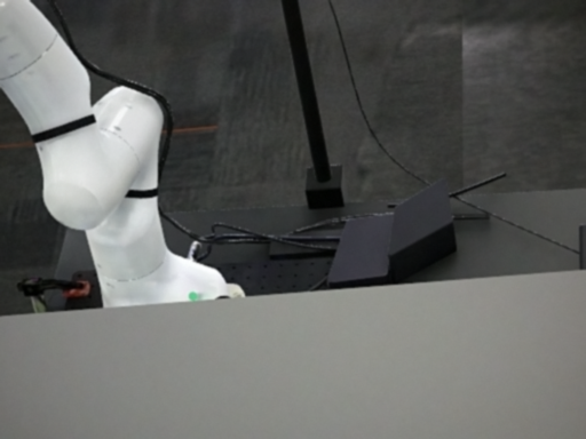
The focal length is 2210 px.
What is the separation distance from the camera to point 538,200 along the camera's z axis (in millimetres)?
3569

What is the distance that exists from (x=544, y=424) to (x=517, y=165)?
2.992 meters

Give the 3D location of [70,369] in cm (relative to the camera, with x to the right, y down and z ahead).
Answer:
(-22.3, 15.0, 221.4)

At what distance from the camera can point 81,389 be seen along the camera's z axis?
87.85 inches

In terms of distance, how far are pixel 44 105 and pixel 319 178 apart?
0.663m

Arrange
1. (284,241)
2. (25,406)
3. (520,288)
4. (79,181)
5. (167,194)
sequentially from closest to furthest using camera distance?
(520,288) < (25,406) < (79,181) < (284,241) < (167,194)

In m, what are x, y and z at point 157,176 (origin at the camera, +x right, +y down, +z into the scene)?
(-0.198, -0.063, 3.237)

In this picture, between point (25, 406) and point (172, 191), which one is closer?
point (25, 406)

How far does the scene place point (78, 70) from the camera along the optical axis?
3108 mm

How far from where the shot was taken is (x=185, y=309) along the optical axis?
7.055 ft

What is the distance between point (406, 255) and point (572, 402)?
4.095ft

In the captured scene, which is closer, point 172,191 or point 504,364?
point 504,364

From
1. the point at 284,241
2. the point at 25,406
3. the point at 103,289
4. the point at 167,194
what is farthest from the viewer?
the point at 167,194

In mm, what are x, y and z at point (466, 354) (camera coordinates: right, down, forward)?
(170, 133, 2170)

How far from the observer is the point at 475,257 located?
11.438 feet

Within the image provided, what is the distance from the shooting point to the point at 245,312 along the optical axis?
7.050 ft

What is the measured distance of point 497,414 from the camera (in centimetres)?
222.2

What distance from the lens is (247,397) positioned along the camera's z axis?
2226mm

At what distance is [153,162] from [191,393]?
1.033 metres

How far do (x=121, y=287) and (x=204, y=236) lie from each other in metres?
0.366

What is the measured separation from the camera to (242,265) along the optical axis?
11.563 feet

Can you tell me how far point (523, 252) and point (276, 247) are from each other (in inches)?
15.64

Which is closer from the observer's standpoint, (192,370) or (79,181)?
(192,370)
